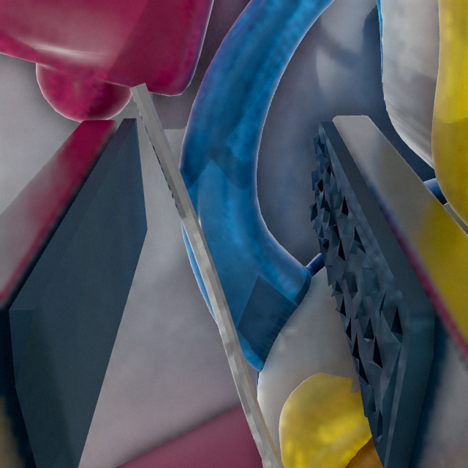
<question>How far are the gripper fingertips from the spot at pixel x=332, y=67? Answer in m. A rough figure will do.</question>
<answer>0.03 m.</answer>
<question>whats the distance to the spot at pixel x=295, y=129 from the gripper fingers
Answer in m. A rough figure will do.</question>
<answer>0.02 m.</answer>
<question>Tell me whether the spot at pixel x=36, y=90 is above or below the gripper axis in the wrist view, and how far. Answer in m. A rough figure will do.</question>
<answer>Up 0.01 m.</answer>
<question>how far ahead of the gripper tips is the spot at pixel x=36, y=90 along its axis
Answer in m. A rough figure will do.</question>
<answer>0.02 m.</answer>
